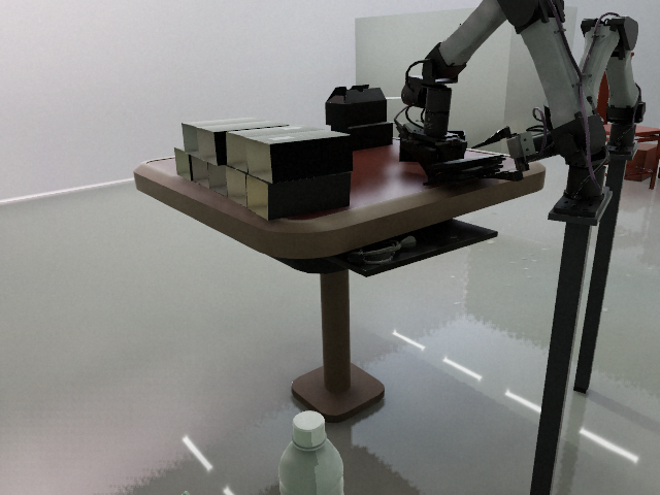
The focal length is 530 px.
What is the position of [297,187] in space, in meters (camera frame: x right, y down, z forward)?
(-0.062, -0.114, 1.007)

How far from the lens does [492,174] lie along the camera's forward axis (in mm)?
1196

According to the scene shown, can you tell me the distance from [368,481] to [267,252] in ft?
2.54

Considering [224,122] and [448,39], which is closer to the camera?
[448,39]

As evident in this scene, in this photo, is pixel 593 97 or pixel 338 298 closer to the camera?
pixel 593 97

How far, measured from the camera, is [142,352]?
2070mm

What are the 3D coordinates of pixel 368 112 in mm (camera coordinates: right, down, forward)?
(123, -429, 1696)

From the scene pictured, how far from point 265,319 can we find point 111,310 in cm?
72.0

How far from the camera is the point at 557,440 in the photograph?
1172mm

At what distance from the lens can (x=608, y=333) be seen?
82.93 inches

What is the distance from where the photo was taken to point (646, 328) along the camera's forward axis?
2136 mm

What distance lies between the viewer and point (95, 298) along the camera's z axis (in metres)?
2.54

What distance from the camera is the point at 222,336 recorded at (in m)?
2.17

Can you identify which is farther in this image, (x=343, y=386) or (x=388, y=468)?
(x=343, y=386)

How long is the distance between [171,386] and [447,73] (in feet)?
4.48

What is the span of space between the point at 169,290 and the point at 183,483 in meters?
1.30

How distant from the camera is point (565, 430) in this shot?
1589 millimetres
